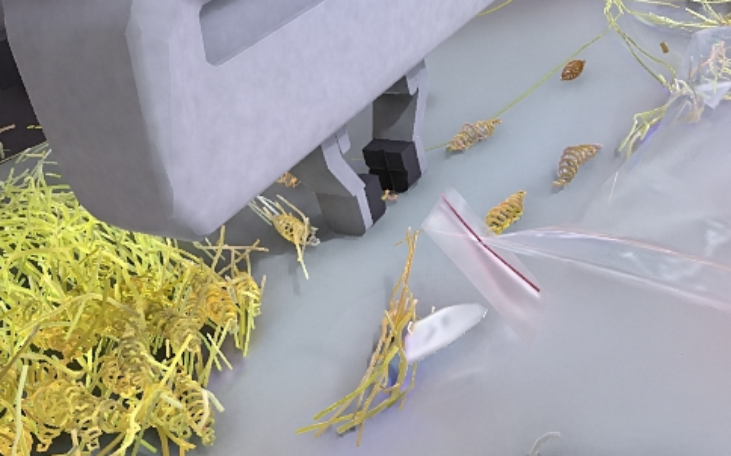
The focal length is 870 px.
The distance of the white scrap at <425, 337> from the point at <381, 85> is about 0.09 m.
Measured from the camera, the farther of the white scrap at <425, 337> and the point at <360, 274> is the point at <360, 274>.
Between the point at <476, 101> and the point at <82, 252>, the nearer to the camera turns out to be the point at <82, 252>.
The depth of the point at <570, 443> is 0.20 m.
